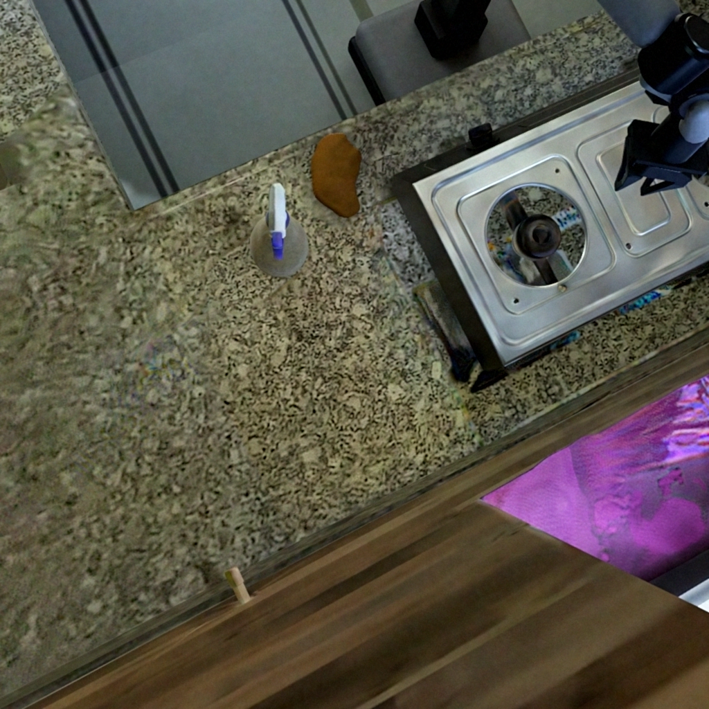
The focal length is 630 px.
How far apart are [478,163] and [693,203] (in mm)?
358

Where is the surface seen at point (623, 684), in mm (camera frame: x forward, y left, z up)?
(336, -143, -175)

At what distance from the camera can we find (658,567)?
0.813 m

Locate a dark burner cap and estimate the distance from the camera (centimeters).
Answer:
(547, 245), 97.2 centimeters

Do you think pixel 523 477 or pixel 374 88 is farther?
pixel 374 88

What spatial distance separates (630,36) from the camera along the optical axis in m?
0.697

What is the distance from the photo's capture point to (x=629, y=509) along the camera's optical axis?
0.818 meters

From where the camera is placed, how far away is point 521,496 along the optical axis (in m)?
0.805

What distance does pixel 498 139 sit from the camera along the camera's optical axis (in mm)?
1001

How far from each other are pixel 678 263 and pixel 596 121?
26.1 centimetres

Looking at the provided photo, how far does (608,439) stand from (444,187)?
0.440 metres

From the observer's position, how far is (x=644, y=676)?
333 mm

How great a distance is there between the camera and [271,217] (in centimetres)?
82.5

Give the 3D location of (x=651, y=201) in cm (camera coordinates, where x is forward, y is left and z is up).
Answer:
(100.8, -47.4, 24.4)

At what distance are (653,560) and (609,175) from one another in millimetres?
581

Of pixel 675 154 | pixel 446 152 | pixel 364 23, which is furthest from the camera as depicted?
pixel 364 23

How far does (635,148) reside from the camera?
32.11 inches

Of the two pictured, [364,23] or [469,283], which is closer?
[469,283]
